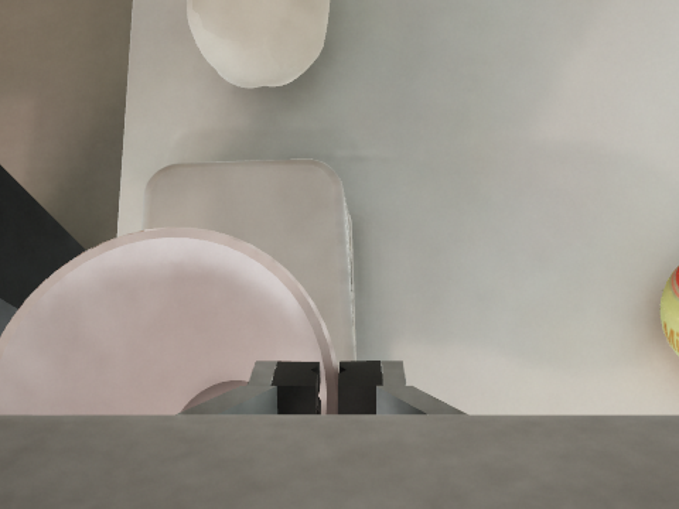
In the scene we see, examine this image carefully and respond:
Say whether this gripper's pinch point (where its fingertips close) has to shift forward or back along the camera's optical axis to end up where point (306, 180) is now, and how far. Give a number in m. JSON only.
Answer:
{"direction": "forward", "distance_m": 0.165}

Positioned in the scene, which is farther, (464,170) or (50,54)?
(50,54)

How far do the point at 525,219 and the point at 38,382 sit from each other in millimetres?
277

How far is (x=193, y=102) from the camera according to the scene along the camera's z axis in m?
0.433

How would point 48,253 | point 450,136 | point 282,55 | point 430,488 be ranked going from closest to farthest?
point 430,488 < point 282,55 < point 450,136 < point 48,253

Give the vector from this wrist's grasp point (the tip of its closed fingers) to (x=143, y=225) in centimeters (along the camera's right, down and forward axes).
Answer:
(-8.3, -4.4, 16.0)

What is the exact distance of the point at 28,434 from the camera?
0.402 ft

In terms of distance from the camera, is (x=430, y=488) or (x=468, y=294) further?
(x=468, y=294)

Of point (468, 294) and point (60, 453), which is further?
point (468, 294)

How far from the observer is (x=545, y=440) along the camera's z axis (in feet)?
0.391

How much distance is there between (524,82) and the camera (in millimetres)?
435

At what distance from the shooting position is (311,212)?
344mm

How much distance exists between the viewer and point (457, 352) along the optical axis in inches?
15.26

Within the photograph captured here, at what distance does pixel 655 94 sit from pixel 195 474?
0.395 metres

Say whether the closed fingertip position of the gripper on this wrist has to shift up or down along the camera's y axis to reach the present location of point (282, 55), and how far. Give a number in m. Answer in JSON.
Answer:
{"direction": "up", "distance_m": 0.125}

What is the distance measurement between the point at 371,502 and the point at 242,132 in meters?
0.343

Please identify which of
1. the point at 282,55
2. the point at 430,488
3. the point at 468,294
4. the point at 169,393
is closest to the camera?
the point at 430,488

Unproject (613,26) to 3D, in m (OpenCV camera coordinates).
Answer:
(0.157, -0.131, 0.446)

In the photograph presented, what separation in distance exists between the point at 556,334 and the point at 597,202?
3.00 inches

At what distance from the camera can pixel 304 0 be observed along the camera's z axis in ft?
1.202

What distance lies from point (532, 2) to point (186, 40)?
0.656 ft

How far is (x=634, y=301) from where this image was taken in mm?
394

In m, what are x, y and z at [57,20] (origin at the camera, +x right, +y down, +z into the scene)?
(-0.476, -0.395, 1.341)

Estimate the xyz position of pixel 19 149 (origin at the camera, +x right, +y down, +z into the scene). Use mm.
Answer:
(-510, -168, 1266)

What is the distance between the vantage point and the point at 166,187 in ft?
1.142

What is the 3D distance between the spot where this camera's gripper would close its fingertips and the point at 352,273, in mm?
214

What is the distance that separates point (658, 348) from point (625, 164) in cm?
10.1
